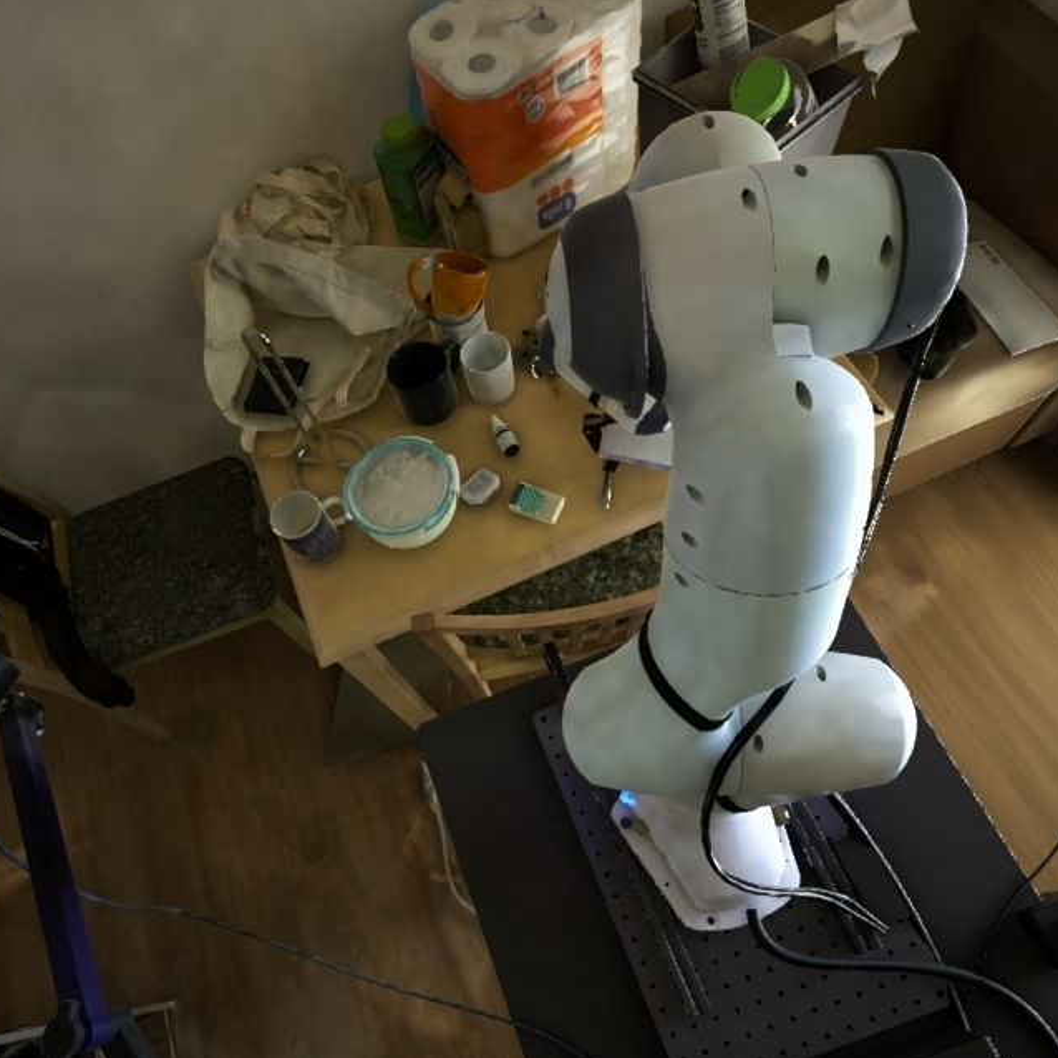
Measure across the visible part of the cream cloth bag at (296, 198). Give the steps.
True span: about 21.3 cm
Opposite edges: (255, 191), (372, 212)
Apparent span = sqrt((372 - 255)^2 + (212 - 191)^2) = 119 px
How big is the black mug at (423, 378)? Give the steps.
True span: about 12.8 cm
Opposite edges: (423, 341), (423, 426)
Apparent span = 426 - 341 = 85 px
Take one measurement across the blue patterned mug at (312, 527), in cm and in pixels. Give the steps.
True span: about 10.1 cm
Opposite edges: (270, 519), (337, 532)
Apparent span = sqrt((337 - 270)^2 + (532 - 519)^2) = 68 px
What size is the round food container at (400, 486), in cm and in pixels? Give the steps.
True span: about 16.2 cm
Opposite edges: (368, 532), (433, 444)
Apparent span = sqrt((433 - 368)^2 + (532 - 444)^2) = 109 px
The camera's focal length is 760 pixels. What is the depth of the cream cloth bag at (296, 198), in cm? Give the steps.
Distance from the camera = focal length * true span / apparent span = 760 * 21.3 / 119 = 136.0 cm
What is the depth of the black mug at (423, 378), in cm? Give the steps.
Distance from the camera = focal length * true span / apparent span = 760 * 12.8 / 85 = 114.4 cm
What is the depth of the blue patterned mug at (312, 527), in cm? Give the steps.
Distance from the camera = focal length * true span / apparent span = 760 * 10.1 / 68 = 112.9 cm
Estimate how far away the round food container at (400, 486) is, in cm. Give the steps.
Distance from the camera = focal length * true span / apparent span = 760 * 16.2 / 109 = 113.0 cm
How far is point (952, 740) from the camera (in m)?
1.616
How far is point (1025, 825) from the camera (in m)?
1.534
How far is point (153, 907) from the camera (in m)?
0.683
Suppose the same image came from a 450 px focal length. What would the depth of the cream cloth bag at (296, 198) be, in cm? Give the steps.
Distance from the camera = focal length * true span / apparent span = 450 * 21.3 / 119 = 80.5 cm
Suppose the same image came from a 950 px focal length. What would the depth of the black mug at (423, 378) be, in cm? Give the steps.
Distance from the camera = focal length * true span / apparent span = 950 * 12.8 / 85 = 143.1 cm
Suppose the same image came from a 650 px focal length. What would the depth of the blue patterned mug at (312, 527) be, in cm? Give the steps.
Distance from the camera = focal length * true span / apparent span = 650 * 10.1 / 68 = 96.5 cm
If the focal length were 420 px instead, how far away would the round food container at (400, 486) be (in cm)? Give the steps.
Distance from the camera = focal length * true span / apparent span = 420 * 16.2 / 109 = 62.4 cm
